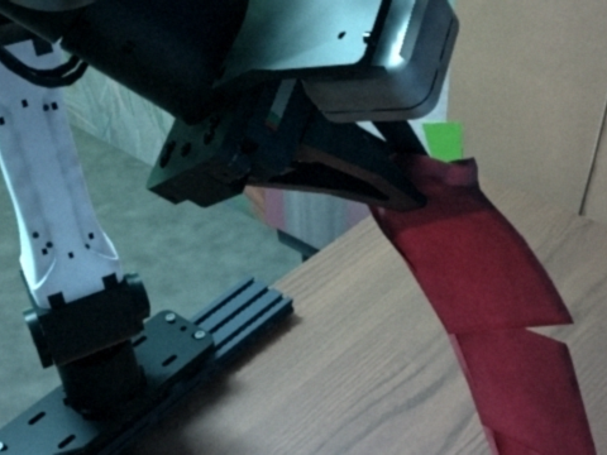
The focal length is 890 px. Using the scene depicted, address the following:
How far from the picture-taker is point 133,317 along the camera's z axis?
665 millimetres

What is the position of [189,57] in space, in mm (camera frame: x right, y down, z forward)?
(-39, -59, 307)

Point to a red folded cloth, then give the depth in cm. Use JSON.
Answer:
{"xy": [508, 367], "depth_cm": 42.5}

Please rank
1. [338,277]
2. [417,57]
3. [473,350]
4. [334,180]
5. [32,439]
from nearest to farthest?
[417,57] < [334,180] < [473,350] < [32,439] < [338,277]

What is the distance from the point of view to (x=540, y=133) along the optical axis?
0.96 metres

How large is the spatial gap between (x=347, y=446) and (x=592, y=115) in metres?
0.43

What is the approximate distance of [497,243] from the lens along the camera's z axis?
1.234 ft

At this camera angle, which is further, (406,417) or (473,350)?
(406,417)

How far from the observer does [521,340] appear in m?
0.40

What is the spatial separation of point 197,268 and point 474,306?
177.2 centimetres

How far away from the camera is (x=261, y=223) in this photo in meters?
2.28

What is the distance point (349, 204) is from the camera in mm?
1375

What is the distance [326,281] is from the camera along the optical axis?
3.024ft

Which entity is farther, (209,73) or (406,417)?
(406,417)

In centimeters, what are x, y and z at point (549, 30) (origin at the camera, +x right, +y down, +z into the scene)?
(25.0, -20.0, 89.5)

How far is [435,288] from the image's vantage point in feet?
1.40

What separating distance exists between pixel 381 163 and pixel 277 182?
0.149 feet

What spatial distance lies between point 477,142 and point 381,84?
0.80 metres
